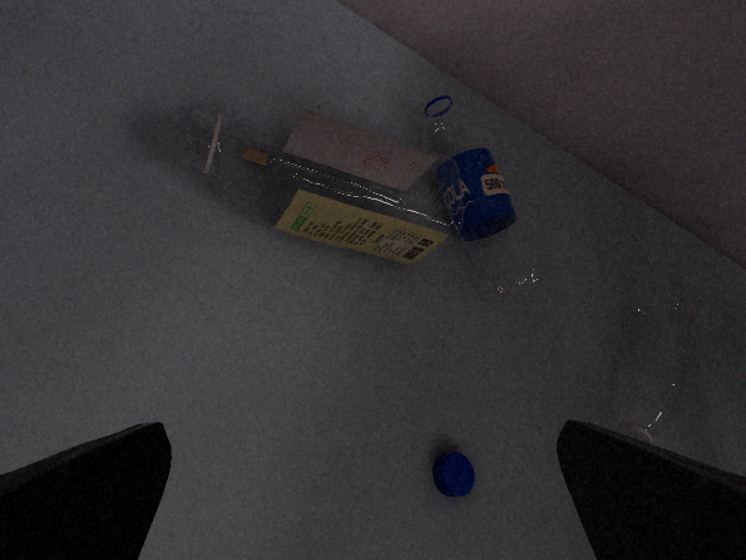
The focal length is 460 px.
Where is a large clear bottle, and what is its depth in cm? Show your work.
Position in the image: (330, 186)
Opposite edges: (188, 134), (462, 222)
Span in pixels = √((462 − 188)² + (222 − 134)²) = 288 px
Physical span ≈ 20.7 cm
Depth = focal length × physical span ÷ span in pixels = 460 × 20.7 ÷ 288 = 33.1 cm
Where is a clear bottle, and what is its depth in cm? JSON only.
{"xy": [483, 222], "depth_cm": 42.5}
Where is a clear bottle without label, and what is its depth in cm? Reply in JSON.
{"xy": [645, 343], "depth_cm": 45.9}
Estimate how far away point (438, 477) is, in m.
0.340
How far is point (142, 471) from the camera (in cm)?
9.9
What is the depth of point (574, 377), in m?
0.461
